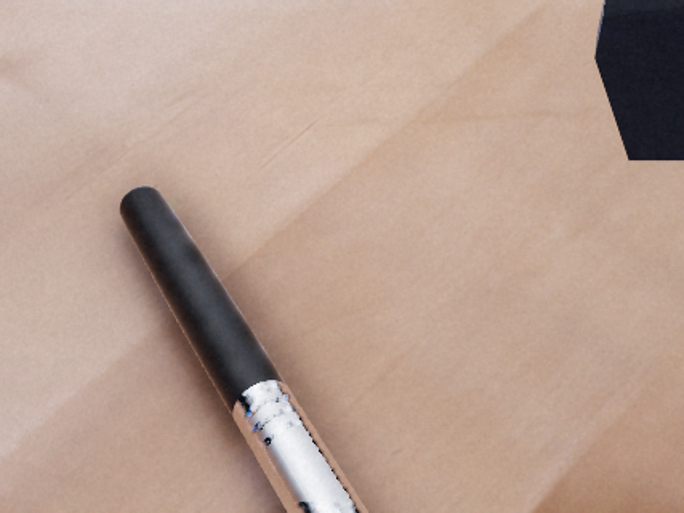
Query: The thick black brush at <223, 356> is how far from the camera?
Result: ~398 millimeters
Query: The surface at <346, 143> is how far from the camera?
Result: ~464 millimeters
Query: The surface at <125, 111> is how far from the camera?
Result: ~473 millimeters
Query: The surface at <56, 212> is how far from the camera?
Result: ~447 millimeters
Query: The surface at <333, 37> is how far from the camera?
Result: ~493 millimeters
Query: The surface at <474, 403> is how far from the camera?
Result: ~406 millimeters
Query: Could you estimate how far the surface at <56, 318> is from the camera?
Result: ~424 millimeters
